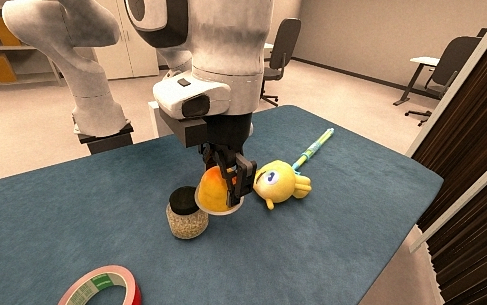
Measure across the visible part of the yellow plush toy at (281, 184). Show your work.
Actual size ≈ 10.5 cm
Opposite edges: (273, 161), (287, 198)
Size in pixels = √((287 − 273)² + (198 − 161)²) = 40 px
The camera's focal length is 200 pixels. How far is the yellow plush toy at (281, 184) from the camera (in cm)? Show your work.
Distance from the camera = focal length × actual size / size in pixels = 200 × 10.5 / 40 = 52.5 cm
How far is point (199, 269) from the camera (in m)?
0.394
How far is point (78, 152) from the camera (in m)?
1.774
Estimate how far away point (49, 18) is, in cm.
52.0
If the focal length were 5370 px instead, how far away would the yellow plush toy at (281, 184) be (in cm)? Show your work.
Distance from the camera = focal length × actual size / size in pixels = 5370 × 10.5 / 40 = 1409.6 cm
